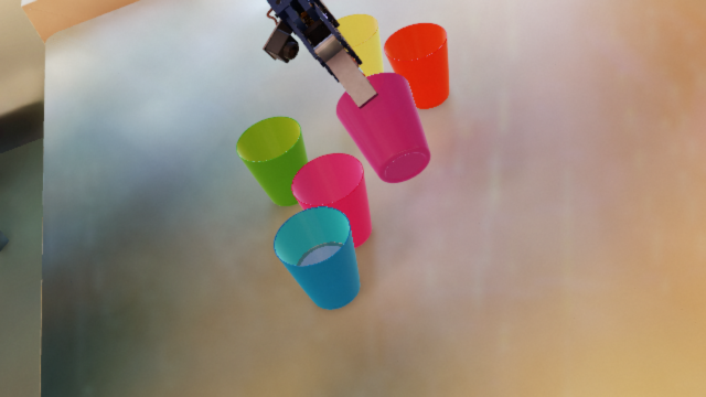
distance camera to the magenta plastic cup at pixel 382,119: 73 centimeters.
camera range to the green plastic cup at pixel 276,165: 88 centimeters.
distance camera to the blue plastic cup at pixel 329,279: 76 centimeters.
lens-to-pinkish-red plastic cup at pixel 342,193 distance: 88 centimeters.
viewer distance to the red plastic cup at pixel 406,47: 100 centimeters.
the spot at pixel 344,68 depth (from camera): 75 centimeters.
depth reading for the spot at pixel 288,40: 78 centimeters.
